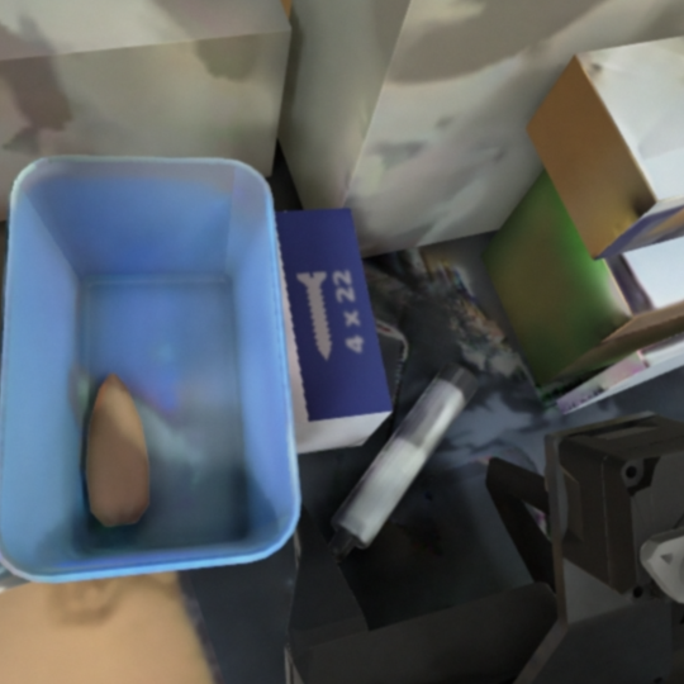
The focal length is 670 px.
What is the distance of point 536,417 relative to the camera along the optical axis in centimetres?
29.5

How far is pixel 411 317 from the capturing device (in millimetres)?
303

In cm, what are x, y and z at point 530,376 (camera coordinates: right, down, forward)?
(8.5, 1.6, 30.3)

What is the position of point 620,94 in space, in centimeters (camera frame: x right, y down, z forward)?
(8.0, -7.1, 19.5)

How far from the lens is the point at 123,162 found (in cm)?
18.2

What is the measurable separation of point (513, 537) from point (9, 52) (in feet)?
0.78

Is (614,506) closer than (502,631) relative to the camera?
Yes

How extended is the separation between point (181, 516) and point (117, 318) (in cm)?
6.9

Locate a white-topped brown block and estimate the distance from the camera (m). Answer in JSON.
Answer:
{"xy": [616, 137], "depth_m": 0.191}

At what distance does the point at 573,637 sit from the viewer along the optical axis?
5.17 inches

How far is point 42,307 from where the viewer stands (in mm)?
182

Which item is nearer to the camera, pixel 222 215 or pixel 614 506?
pixel 614 506

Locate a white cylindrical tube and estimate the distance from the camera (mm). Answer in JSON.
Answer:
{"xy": [390, 464], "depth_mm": 256}

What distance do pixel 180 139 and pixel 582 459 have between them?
214mm

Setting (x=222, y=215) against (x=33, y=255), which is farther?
(x=222, y=215)

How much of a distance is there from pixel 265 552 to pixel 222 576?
108 millimetres

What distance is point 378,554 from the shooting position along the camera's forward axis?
10.23 inches

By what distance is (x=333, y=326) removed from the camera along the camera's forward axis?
9.34 inches

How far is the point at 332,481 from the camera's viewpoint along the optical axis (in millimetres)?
267
